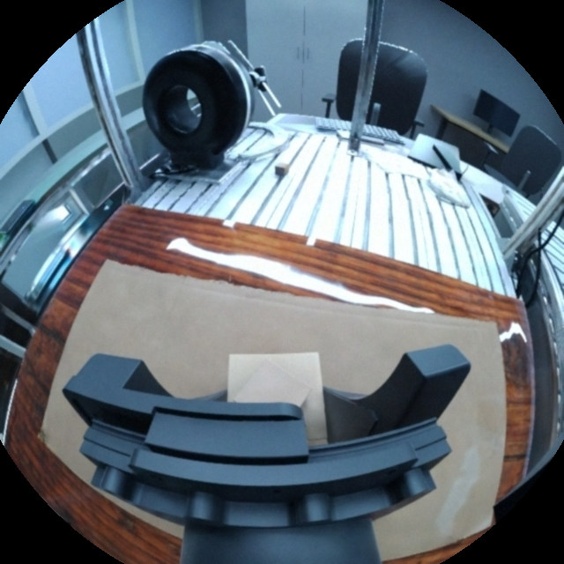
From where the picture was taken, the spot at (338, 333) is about 21.2cm away.
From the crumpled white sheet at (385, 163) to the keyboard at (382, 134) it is 23.1cm.
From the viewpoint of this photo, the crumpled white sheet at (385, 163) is 42.2cm away.
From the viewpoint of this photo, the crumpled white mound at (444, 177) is 39.3cm away.
